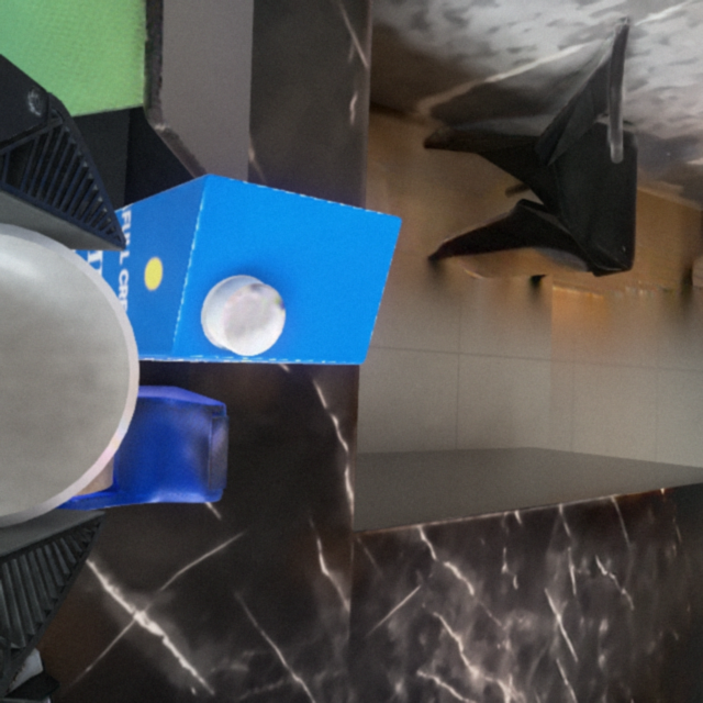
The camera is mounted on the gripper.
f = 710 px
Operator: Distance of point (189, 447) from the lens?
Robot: Point (189, 447) sits about 39 centimeters away.
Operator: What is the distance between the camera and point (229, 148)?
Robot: Looks like 35 centimeters.
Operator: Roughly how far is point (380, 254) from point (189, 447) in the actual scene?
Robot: Estimated: 17 centimeters.
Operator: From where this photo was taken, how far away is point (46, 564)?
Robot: 15 centimeters or so.
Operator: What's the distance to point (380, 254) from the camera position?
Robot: 30 centimeters.
